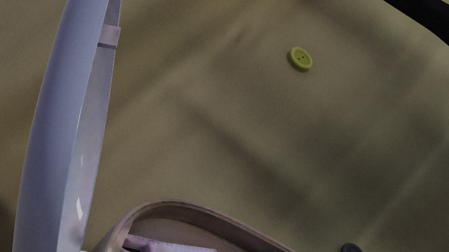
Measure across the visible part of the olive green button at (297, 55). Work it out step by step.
Physical span ≈ 1.2 cm
Edge pixels: (290, 48), (310, 68)
Span in the image = √((310 - 290)² + (68 - 48)²) = 28 px
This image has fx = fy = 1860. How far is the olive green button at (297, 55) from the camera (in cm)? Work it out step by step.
Distance = focal length × physical span / span in the image = 1860 × 1.2 / 28 = 79.7 cm
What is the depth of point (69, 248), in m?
0.61
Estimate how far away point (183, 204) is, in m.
0.64
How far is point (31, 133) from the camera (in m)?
0.51
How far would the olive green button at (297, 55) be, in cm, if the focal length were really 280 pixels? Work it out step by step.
Distance = focal length × physical span / span in the image = 280 × 1.2 / 28 = 12.0 cm
